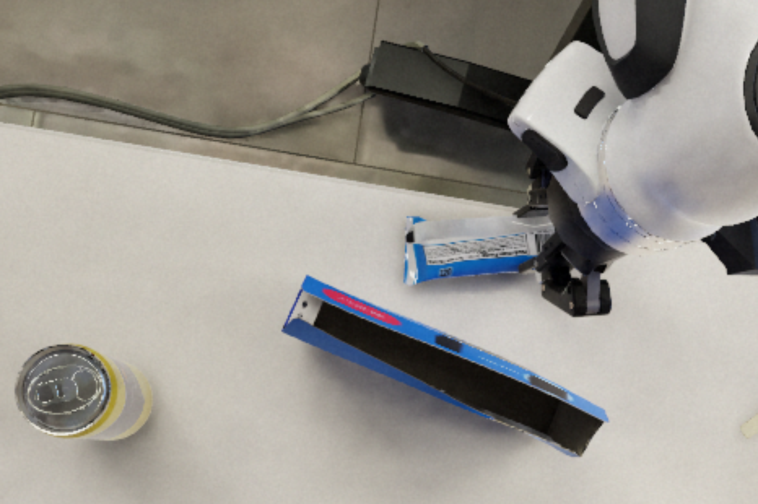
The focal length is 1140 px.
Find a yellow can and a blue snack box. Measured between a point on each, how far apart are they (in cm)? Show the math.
Yellow can: pixel (62, 394), depth ≈ 66.4 cm
Blue snack box: pixel (446, 379), depth ≈ 84.2 cm
Difference across the image ≈ 21.3 cm
Depth difference = 84.2 − 66.4 = 17.8 cm
Distance = √(difference across the image² + depth difference²) = √(21.3² + 17.8²) = 27.8 cm
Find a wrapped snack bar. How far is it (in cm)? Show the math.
Location: (482, 256)
Edge pixels: (478, 218), (479, 274)
Size in the image = √((479 − 478)² + (274 − 218)²) = 56 px
Physical size ≈ 4.1 cm
Depth = focal length × physical size ÷ size in the image = 1140 × 4.1 ÷ 56 = 83.5 cm
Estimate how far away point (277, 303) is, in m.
0.828
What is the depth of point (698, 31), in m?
0.536
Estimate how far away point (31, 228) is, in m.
0.806
